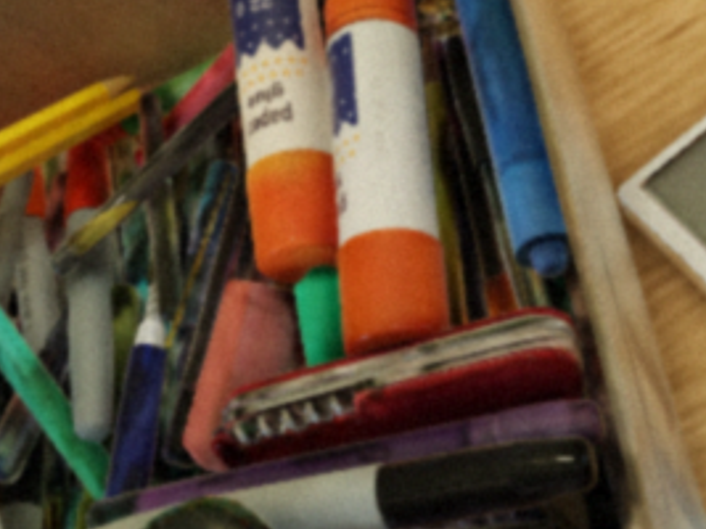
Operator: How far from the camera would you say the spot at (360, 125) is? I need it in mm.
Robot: 325 millimetres.
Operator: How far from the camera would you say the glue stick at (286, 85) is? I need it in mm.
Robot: 344 millimetres.
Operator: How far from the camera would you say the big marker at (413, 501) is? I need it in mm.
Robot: 274 millimetres.
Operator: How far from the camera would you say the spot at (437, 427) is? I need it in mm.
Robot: 296 millimetres.
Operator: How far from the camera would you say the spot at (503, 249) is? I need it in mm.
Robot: 320 millimetres.
